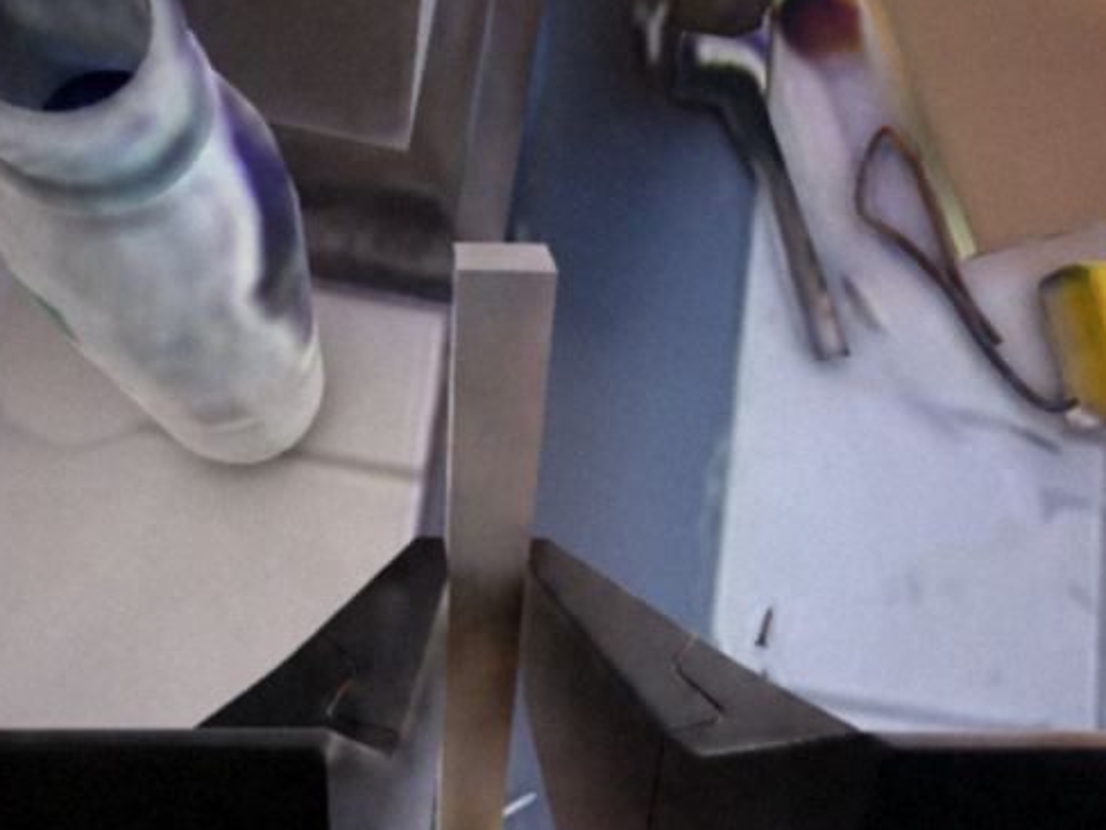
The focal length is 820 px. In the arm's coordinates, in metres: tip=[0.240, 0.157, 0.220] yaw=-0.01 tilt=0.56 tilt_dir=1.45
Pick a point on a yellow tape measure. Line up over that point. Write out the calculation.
Yellow tape measure: at (1100, 345)
Going straight down, the gripper lands at: (401, 597)
Offset right in the image: about 0.277 m
Offset up in the image: about 0.101 m
Image right, in the arm's axes = (cos(yaw), sin(yaw)) = (cos(-0.01), sin(-0.01)) = (1.000, -0.010)
Image up, in the arm's axes = (-sin(yaw), cos(yaw)) = (0.010, 1.000)
Move = offset right * image right + offset up * image up = 0.277 * (1.000, -0.010) + 0.101 * (0.010, 1.000) = (0.278, 0.098) m
Goal = tip + move = (0.240, 0.157) + (0.278, 0.098) = (0.518, 0.255) m
Distance to move = sqrt(0.278^2 + 0.098^2) = 0.295 m
Lined up to begin with (within 0.02 m)? 0.295 >= 0.02, so no
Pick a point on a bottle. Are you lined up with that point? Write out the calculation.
Bottle: at (116, 121)
Going straight down, the gripper lands at: (401, 597)
Offset right in the image: about -0.051 m
Offset up in the image: about 0.063 m
Image right, in the arm's axes = (cos(yaw), sin(yaw)) = (cos(-0.01), sin(-0.01)) = (1.000, -0.010)
Image up, in the arm's axes = (-sin(yaw), cos(yaw)) = (0.010, 1.000)
Move = offset right * image right + offset up * image up = -0.051 * (1.000, -0.010) + 0.063 * (0.010, 1.000) = (-0.050, 0.064) m
Goal = tip + move = (0.240, 0.157) + (-0.050, 0.064) = (0.190, 0.221) m
Distance to move = sqrt((-0.050)^2 + 0.064^2) = 0.081 m
Lined up (within 0.02 m)? 0.081 >= 0.02, so no
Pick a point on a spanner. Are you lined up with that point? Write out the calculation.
Spanner: at (715, 66)
Going straight down, the gripper lands at: (401, 597)
Offset right in the image: about 0.130 m
Offset up in the image: about 0.223 m
Image right, in the arm's axes = (cos(yaw), sin(yaw)) = (cos(-0.01), sin(-0.01)) = (1.000, -0.010)
Image up, in the arm's axes = (-sin(yaw), cos(yaw)) = (0.010, 1.000)
Move = offset right * image right + offset up * image up = 0.130 * (1.000, -0.010) + 0.223 * (0.010, 1.000) = (0.132, 0.222) m
Goal = tip + move = (0.240, 0.157) + (0.132, 0.222) = (0.372, 0.379) m
Distance to move = sqrt(0.132^2 + 0.222^2) = 0.258 m
Lined up (within 0.02 m)? 0.258 >= 0.02, so no
